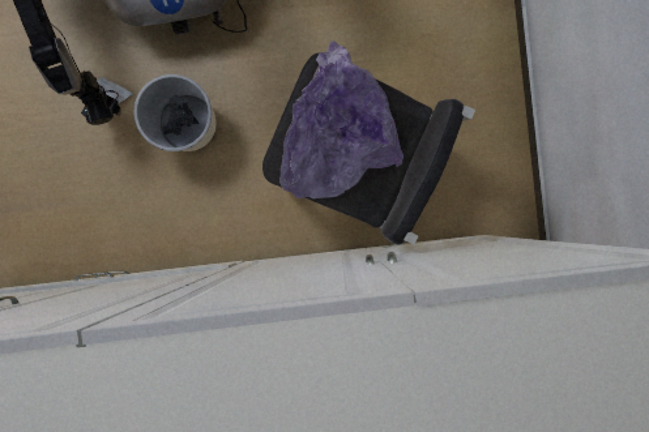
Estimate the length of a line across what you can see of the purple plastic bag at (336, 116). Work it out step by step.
True size ≈ 31.4 cm
Opposite edges: (283, 143), (385, 93)
Size in pixels = √((385 − 283)² + (143 − 93)²) = 114 px
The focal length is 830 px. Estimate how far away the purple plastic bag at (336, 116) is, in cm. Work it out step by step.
Depth = focal length × true size / size in pixels = 830 × 31.4 / 114 = 228.6 cm
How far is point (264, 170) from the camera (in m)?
2.314
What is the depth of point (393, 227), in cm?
205.9
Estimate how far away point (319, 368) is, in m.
0.997
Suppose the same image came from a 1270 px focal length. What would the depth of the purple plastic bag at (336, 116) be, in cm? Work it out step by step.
Depth = focal length × true size / size in pixels = 1270 × 31.4 / 114 = 349.8 cm
